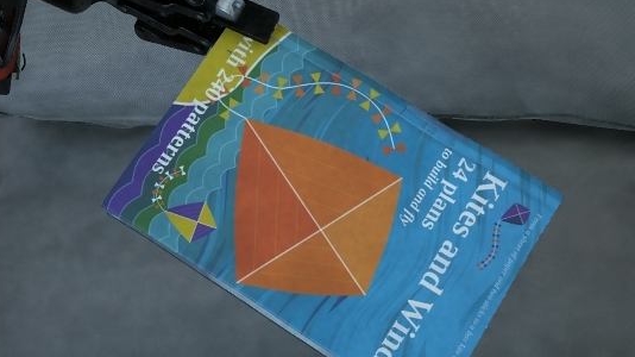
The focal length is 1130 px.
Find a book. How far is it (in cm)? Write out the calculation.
Position in the image: (218, 177)
Opposite edges: (168, 109), (497, 307)
Size in pixels = sqrt((497 - 168)^2 + (307 - 109)^2) = 384 px
True size: about 23.2 cm
Distance from the camera = focal length * true size / size in pixels = 1130 * 23.2 / 384 = 68.3 cm
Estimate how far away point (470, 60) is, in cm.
102.8
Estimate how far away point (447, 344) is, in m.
0.666
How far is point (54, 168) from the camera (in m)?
1.086
